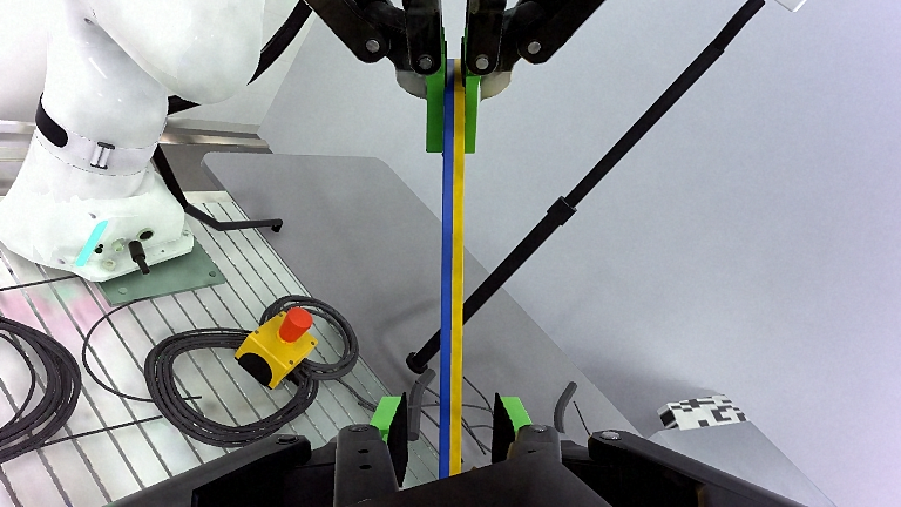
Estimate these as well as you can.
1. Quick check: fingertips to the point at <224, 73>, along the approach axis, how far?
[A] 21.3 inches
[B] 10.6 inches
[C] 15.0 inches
[B] 10.6 inches
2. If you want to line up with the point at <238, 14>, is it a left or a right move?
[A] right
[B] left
[B] left
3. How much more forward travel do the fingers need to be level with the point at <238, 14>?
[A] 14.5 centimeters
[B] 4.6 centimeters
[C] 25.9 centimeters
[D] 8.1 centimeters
[C] 25.9 centimeters
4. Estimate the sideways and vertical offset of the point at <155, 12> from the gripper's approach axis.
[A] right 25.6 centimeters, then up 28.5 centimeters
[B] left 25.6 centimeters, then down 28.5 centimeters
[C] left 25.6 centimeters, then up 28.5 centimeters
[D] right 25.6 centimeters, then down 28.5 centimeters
[C] left 25.6 centimeters, then up 28.5 centimeters
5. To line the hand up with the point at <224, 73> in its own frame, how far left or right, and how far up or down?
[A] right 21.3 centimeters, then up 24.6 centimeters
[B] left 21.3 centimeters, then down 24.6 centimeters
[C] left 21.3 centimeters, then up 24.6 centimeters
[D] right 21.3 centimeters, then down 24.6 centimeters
[C] left 21.3 centimeters, then up 24.6 centimeters
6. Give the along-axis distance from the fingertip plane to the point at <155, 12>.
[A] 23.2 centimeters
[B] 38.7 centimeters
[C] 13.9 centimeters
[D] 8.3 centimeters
[A] 23.2 centimeters
